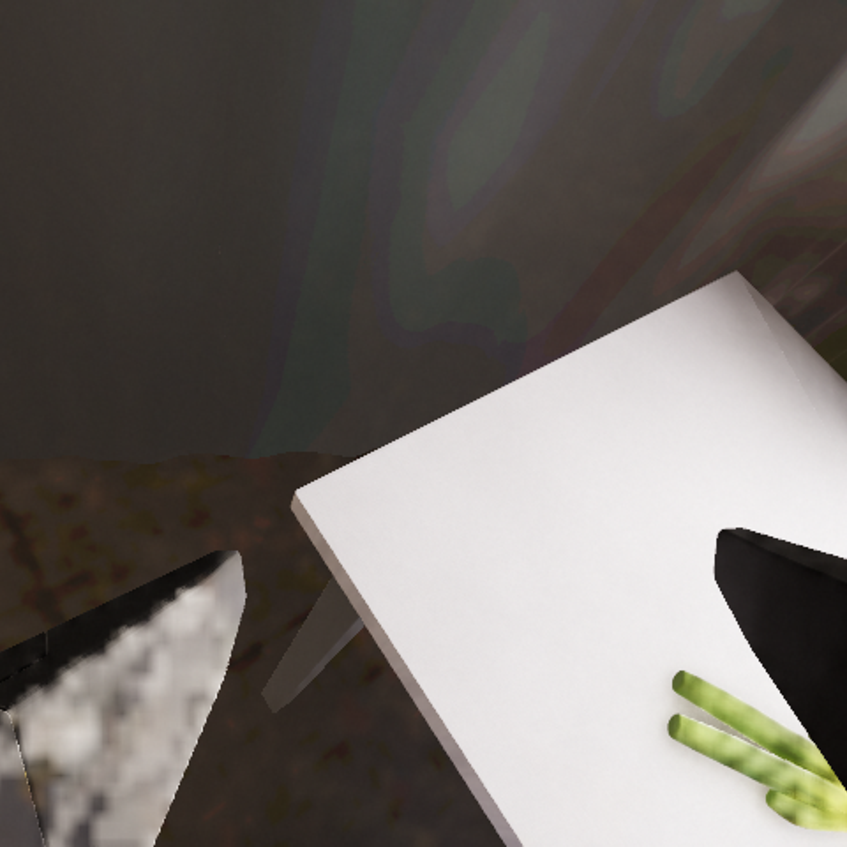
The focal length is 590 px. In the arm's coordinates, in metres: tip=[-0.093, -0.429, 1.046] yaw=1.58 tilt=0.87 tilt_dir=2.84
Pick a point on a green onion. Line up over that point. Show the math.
Green onion: pixel (816, 809)
Spot straight below the gripper: (228, 775)
Offset right in the picture ≈ 0.322 m
Offset up in the picture ≈ -0.058 m
Picture right, in the arm's axes = (cos(yaw), sin(yaw)) = (cos(1.58), sin(1.58)) = (-0.009, 1.000)
Picture up, in the arm's axes = (-sin(yaw), cos(yaw)) = (-1.000, -0.009)
Move = offset right · picture right + offset up · picture up = 0.322 · (-0.009, 1.000) + (-0.058) · (-1.000, -0.009) = (0.055, 0.323) m
Target = tip + move = (-0.093, -0.429) + (0.055, 0.323) = (-0.038, -0.106) m
Length of the move = √(0.055² + 0.323²) = 0.328 m
Lined up before the move (within 0.02 m)? 0.328 ≥ 0.02, so no
